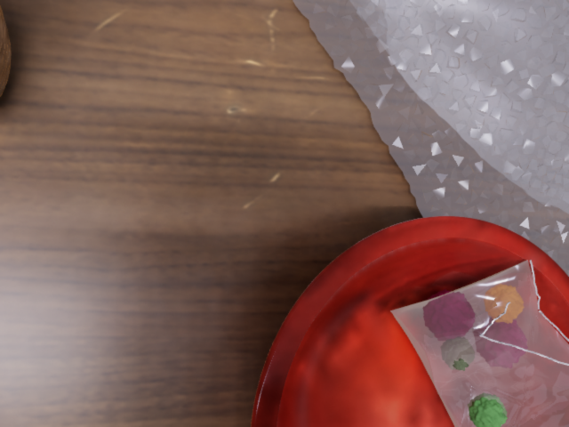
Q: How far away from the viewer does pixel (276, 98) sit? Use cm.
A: Looks like 26.5 cm.
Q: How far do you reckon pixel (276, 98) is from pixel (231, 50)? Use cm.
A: Straight line: 2.9 cm.
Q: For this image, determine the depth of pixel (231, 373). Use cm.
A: I'd say 24.9 cm.
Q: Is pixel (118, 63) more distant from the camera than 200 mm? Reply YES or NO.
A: YES.
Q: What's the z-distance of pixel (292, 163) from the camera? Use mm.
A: Looks like 265 mm.
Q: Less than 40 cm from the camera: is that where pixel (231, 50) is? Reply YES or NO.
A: YES.
